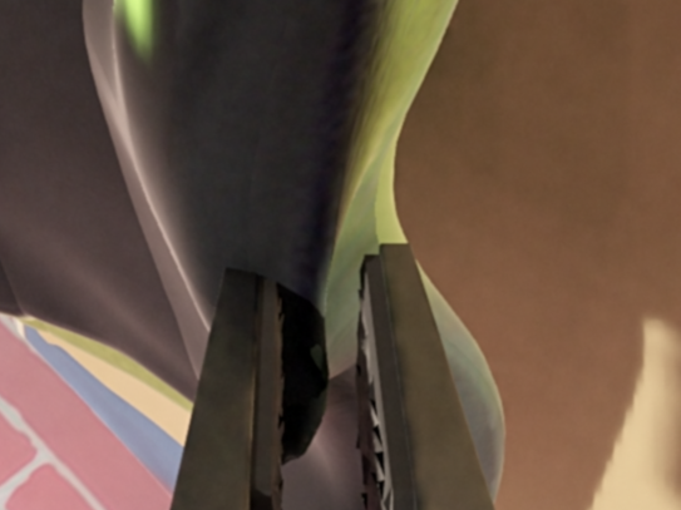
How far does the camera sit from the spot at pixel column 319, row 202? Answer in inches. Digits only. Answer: 4.8
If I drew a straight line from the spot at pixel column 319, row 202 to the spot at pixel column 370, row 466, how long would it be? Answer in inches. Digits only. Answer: 1.2
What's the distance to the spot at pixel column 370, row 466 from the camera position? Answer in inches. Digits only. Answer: 4.7
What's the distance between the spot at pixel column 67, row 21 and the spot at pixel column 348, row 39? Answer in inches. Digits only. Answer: 3.5
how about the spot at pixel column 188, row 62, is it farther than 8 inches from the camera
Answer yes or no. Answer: No.
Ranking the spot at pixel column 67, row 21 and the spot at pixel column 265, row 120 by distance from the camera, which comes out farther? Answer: spot at pixel column 67, row 21
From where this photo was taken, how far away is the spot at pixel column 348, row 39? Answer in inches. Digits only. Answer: 4.5
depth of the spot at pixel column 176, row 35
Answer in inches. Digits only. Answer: 4.8
